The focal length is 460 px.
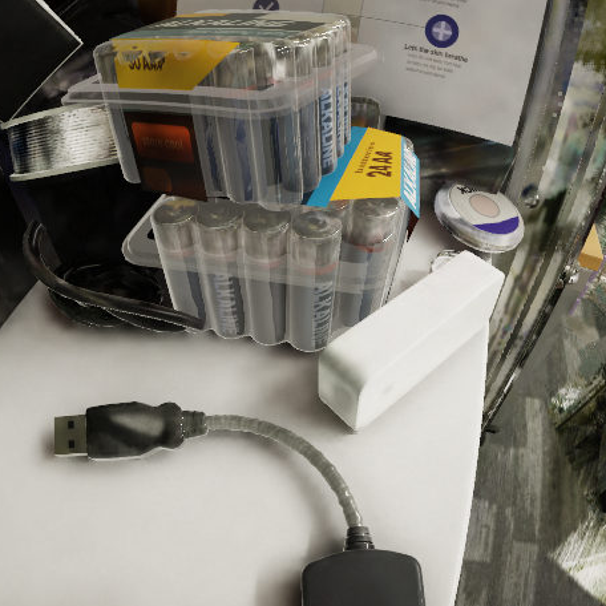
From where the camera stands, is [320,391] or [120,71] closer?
[120,71]

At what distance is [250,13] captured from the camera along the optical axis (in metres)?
0.12

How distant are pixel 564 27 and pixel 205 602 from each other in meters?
0.23

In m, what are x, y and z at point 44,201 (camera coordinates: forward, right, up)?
(0.153, -0.097, 0.040)

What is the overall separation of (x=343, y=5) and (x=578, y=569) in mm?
1718

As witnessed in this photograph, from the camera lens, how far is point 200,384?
14.5cm

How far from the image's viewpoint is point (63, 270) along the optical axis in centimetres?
16.2

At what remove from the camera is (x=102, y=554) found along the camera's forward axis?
10.5cm

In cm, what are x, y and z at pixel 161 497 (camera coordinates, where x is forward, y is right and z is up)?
(11.8, -4.1, -5.4)

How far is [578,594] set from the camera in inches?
44.03

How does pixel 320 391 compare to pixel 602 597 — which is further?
pixel 602 597

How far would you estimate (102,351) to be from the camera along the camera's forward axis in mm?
156

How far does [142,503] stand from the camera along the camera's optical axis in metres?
0.12

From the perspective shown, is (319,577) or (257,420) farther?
(257,420)

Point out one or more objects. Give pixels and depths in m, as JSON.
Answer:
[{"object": "battery pack", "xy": [169, 108], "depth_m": 0.099}]

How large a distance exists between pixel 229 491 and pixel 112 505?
36mm

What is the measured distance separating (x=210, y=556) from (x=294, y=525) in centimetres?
2.4

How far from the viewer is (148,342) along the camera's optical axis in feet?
0.52
